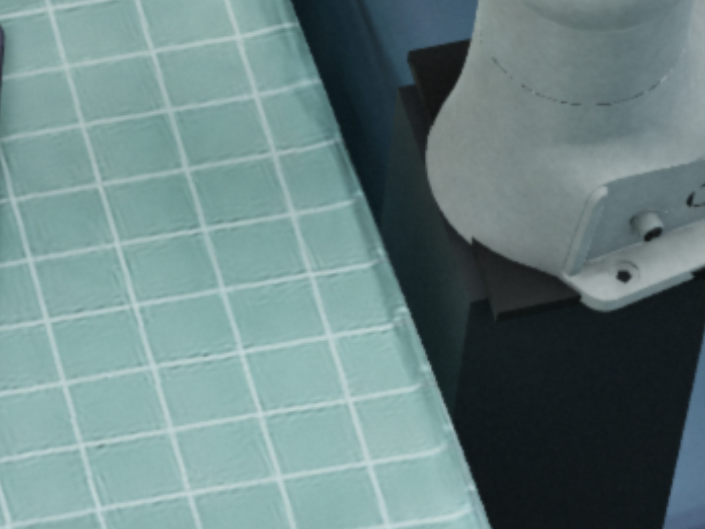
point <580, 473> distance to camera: 3.48 meters
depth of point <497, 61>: 3.19 meters
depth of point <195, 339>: 3.26 meters
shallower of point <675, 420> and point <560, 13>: Point <560, 13>
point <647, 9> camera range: 2.99 meters
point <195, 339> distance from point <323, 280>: 0.08 meters
